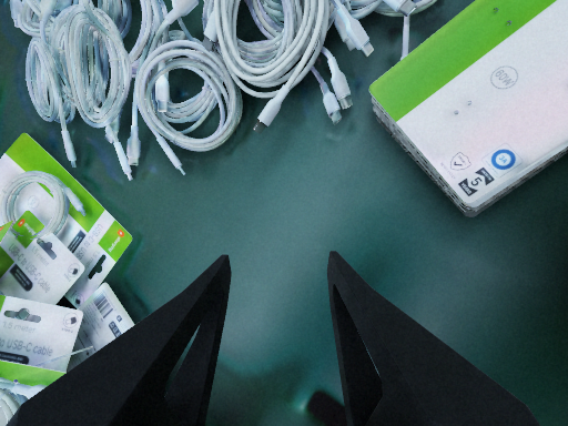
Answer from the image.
In the left-right direction, how far is the white coil at pixel x=151, y=117 from the fingers? (Unit: m) Answer in JSON. Use signs: + is right.
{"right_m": -0.111}
The white coiled cable at pixel x=226, y=14, relative to the gripper: left side or right side? Answer in JSON.
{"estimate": "left"}
In the photo, does the spot at pixel x=362, y=255 appear to the left of the hand? Answer in JSON.
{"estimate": false}
tool tip to the spot at pixel x=54, y=178, distance please
(Unit: m) Answer in JSON.
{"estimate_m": 0.273}
